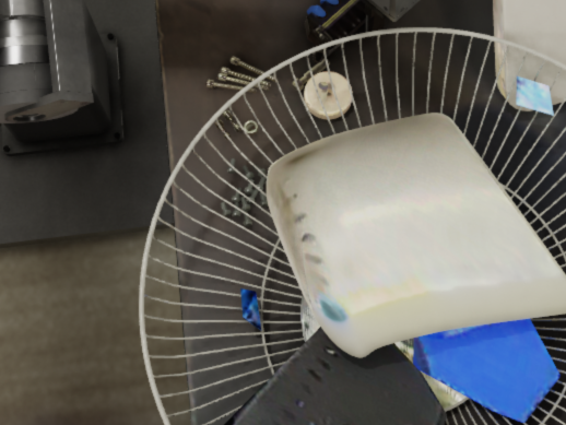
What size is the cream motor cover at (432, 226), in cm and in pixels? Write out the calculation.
Physical size ≈ 17.4 cm
Opposite edges: (287, 257), (518, 208)
Apparent size = √((518 - 287)² + (257 - 208)²) = 236 px
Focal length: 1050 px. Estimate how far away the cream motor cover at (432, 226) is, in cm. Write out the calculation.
Distance from the camera = focal length × physical size / apparent size = 1050 × 17.4 / 236 = 77.4 cm
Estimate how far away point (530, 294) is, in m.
0.766
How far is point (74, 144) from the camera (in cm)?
170.3
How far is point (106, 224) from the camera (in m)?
1.670
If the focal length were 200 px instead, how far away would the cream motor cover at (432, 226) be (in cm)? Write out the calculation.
Distance from the camera = focal length × physical size / apparent size = 200 × 17.4 / 236 = 14.7 cm
